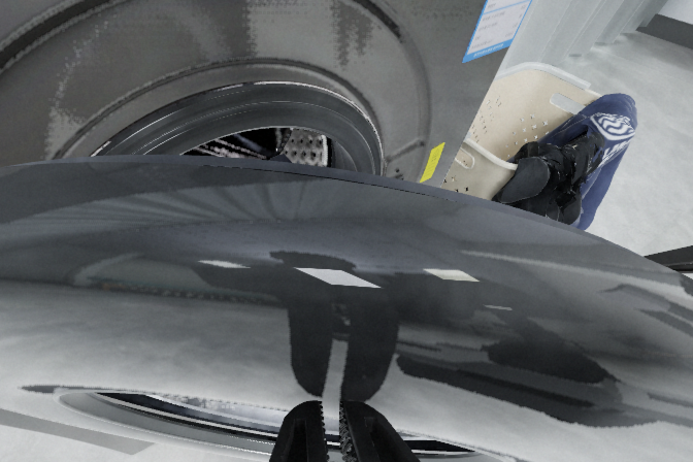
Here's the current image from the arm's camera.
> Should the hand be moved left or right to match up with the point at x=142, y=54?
left
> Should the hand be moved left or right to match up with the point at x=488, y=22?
right
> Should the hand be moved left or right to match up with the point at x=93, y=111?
left
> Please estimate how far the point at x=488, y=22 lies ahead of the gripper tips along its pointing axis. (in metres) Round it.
0.22
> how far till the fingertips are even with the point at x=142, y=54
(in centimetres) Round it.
11
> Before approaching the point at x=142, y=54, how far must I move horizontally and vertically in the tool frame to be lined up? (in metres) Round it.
left 0.09; up 0.13
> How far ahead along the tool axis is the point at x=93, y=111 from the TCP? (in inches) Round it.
5
